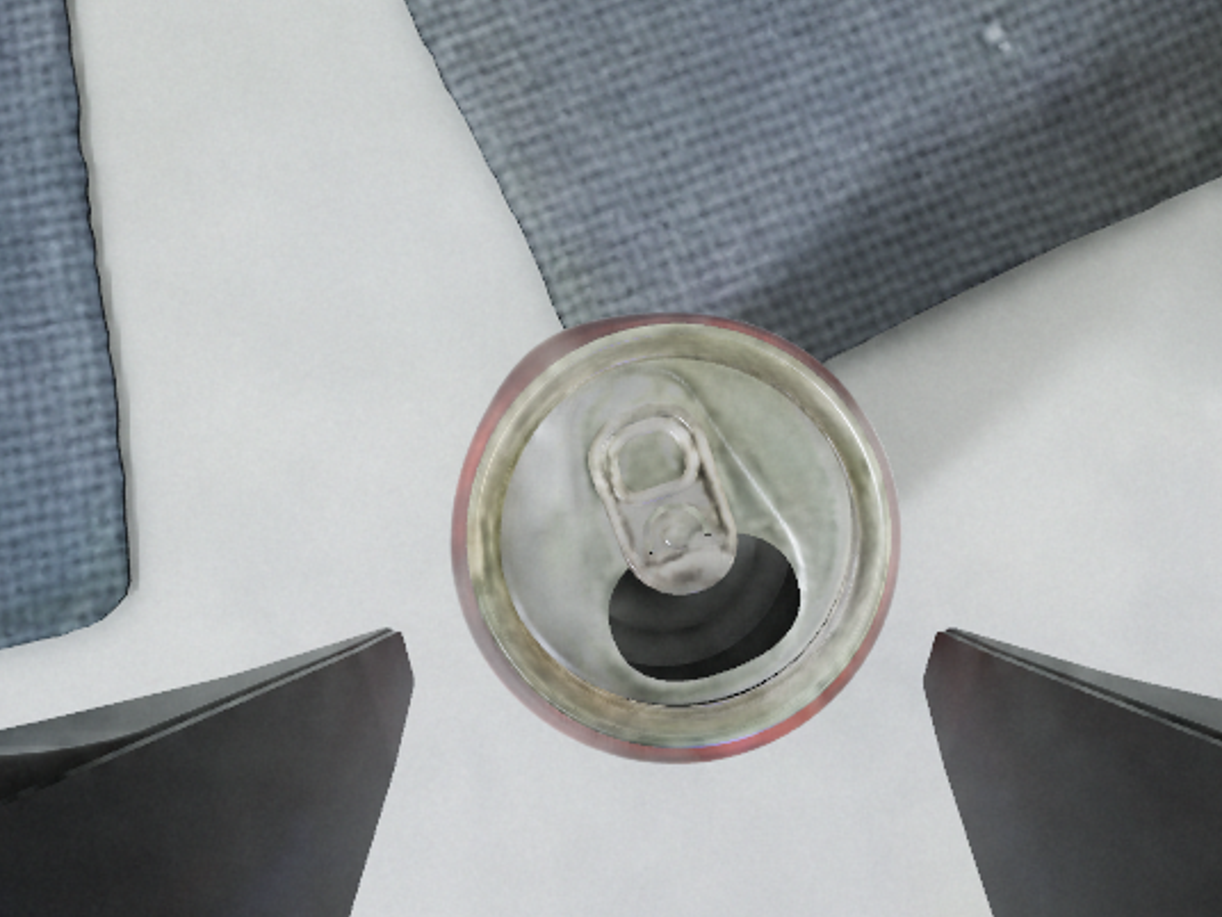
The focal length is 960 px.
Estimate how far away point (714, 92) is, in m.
0.25
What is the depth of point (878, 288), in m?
0.24
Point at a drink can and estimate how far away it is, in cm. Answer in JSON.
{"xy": [598, 582], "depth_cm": 12.6}
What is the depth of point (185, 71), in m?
0.25
